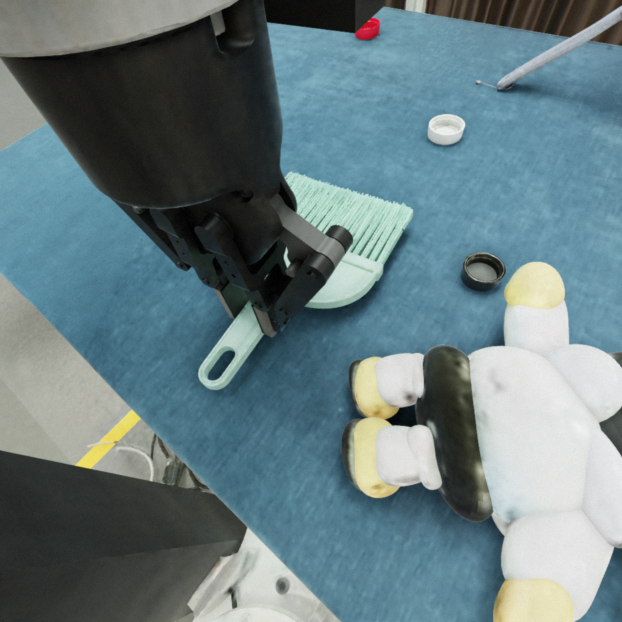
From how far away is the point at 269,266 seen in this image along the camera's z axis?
18.2 cm

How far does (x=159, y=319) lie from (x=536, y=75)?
17.71 inches

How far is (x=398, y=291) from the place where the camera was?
0.844 ft

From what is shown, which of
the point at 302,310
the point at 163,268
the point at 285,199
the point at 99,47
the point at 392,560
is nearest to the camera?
the point at 99,47

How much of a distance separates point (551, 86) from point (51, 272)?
1.689 ft

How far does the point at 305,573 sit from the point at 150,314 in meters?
0.20

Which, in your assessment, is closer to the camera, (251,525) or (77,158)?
(77,158)

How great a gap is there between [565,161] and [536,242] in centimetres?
10.1

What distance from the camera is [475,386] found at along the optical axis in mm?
161

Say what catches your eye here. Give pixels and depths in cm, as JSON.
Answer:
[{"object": "black cap", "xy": [491, 268], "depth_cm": 25.4}]

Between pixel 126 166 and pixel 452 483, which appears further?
pixel 452 483

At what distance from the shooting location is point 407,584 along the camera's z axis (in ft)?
0.56

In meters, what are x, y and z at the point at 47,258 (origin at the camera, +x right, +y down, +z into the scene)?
(-0.237, -0.047, 0.318)

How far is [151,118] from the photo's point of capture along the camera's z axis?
3.61 inches

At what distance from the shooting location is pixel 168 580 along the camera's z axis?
1.517ft

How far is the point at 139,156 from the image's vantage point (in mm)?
100

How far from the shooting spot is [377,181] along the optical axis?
0.32m

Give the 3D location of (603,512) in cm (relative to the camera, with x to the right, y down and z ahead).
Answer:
(10.7, 7.4, 13.0)
